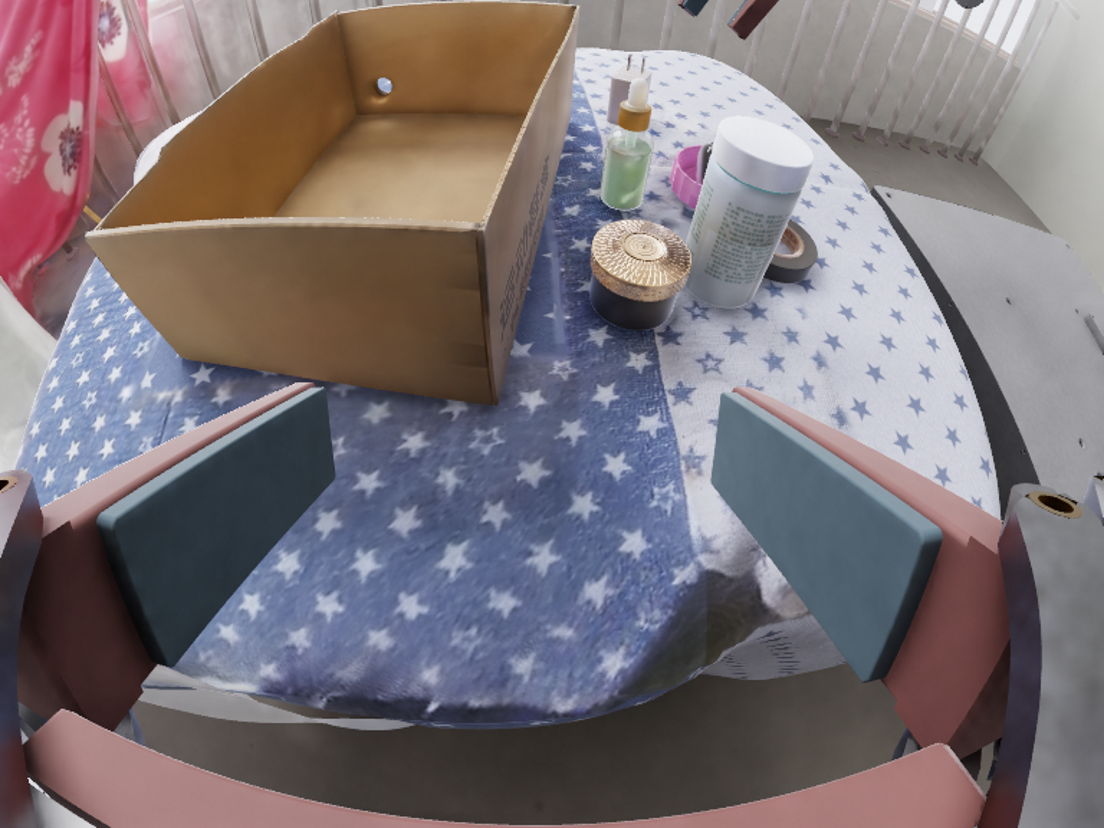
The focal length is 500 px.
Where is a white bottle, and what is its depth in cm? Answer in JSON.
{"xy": [730, 229], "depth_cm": 22.4}
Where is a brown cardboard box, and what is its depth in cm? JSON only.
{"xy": [332, 269], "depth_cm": 16.3}
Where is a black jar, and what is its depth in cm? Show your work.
Location: (614, 306)
Edge pixels: (589, 295), (669, 316)
Span in pixels = √((669 − 589)² + (316 − 295)²) = 83 px
Physical span ≈ 4.4 cm
Distance from the camera = focal length × physical span ÷ span in pixels = 500 × 4.4 ÷ 83 = 26.5 cm
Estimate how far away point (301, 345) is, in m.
0.21
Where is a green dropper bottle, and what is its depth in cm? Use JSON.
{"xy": [617, 194], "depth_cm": 30.1}
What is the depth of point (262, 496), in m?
0.07
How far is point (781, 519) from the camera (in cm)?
6.6
